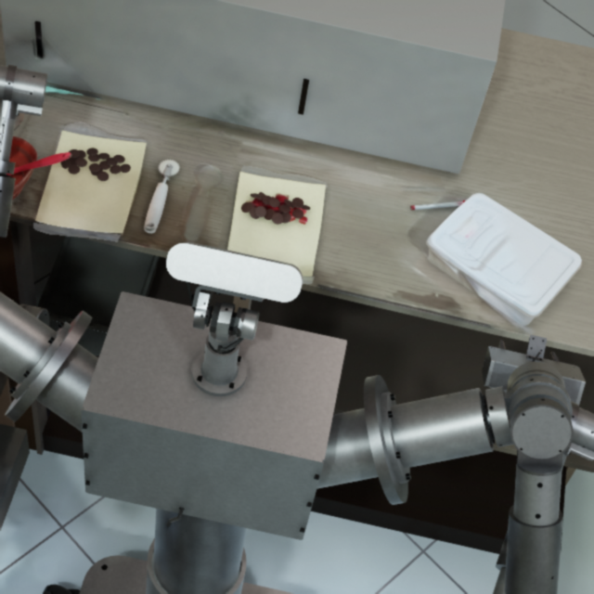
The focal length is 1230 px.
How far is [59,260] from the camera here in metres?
2.537

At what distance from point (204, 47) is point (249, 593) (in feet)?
3.593

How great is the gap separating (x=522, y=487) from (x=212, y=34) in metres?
1.126

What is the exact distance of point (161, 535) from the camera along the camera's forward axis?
1.783 m

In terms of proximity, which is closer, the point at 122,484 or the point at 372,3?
the point at 122,484

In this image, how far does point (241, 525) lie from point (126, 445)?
21.5 cm

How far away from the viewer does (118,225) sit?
2.244 m

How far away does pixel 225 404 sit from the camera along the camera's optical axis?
1.470 meters

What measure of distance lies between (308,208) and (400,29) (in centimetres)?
37.1

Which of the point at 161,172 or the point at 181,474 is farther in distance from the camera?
the point at 161,172

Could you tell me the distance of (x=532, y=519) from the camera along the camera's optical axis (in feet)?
4.896

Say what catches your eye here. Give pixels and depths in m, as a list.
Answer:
- white plastic box [527, 318]: 2.193 m
- brown chocolate chips [281, 218]: 2.284 m
- red pastry brush [32, 165]: 2.217 m
- white pastry wheel cutter [160, 199]: 2.270 m
- pale yellow sheet [101, 209]: 2.265 m

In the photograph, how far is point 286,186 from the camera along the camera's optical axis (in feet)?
7.712

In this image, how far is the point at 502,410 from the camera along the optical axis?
151.2 centimetres

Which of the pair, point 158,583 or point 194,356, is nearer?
point 194,356

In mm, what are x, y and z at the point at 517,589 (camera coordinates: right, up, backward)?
(275, -366, -1531)

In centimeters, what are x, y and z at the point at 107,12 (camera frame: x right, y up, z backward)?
(-34.9, 52.3, -225.3)

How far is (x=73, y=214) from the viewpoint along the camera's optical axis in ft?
7.382
